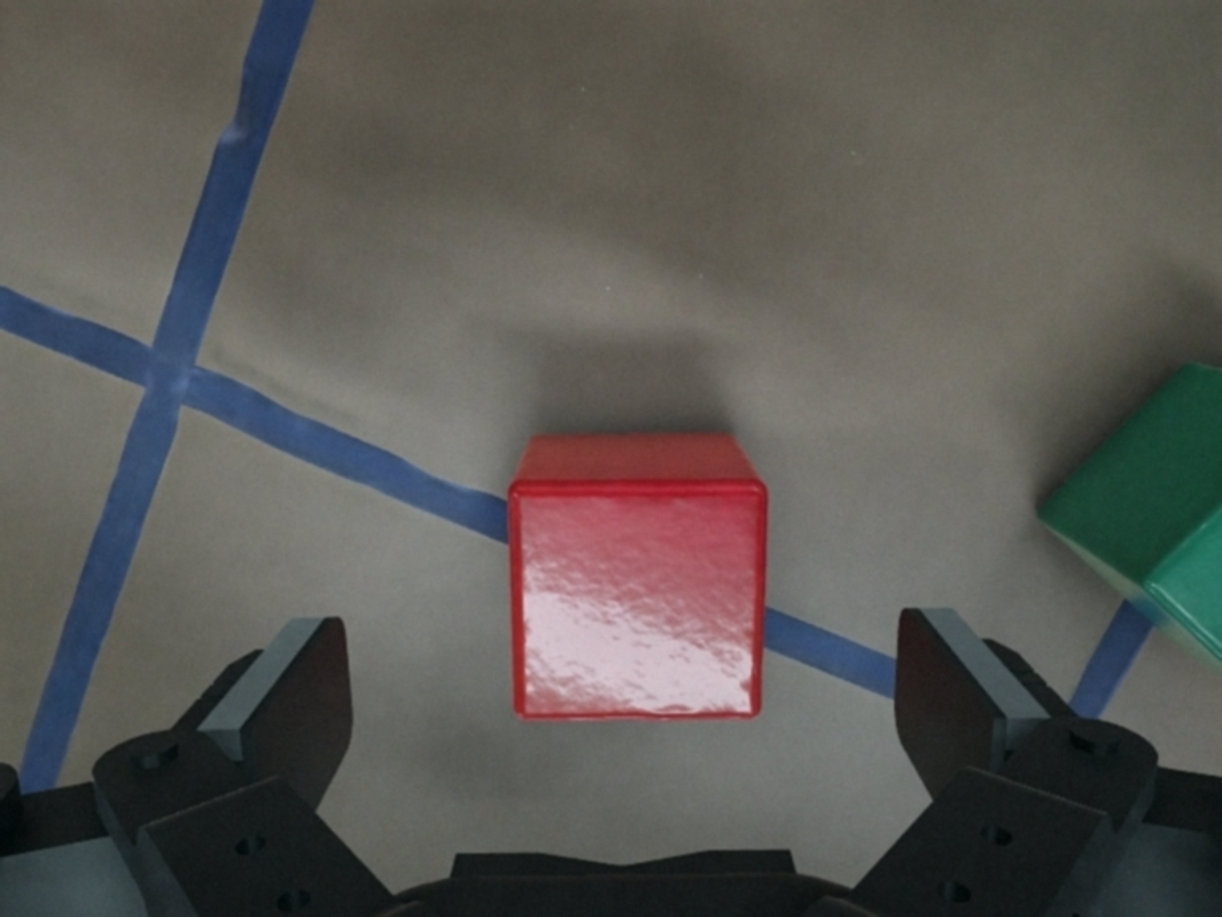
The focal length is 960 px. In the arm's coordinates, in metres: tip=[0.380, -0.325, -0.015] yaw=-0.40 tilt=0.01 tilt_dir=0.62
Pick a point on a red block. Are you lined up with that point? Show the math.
Red block: at (592, 556)
Spot straight below the gripper: (620, 592)
Error right in the image ≈ -0.005 m
Error up in the image ≈ 0.008 m
Image right, in the arm's axes = (cos(yaw), sin(yaw)) = (cos(-0.40), sin(-0.40)) = (0.921, -0.389)
Image up, in the arm's axes = (-sin(yaw), cos(yaw)) = (0.389, 0.921)
Move = error right × image right + error up × image up = -0.005 × (0.921, -0.389) + 0.008 × (0.389, 0.921) = (-0.001, 0.009) m
Target = tip + move = (0.380, -0.325) + (-0.001, 0.009) = (0.379, -0.316) m
Distance to move = √((-0.001)² + 0.009²) = 0.009 m
Lined up (within 0.02 m)? 0.009 < 0.02, so yes
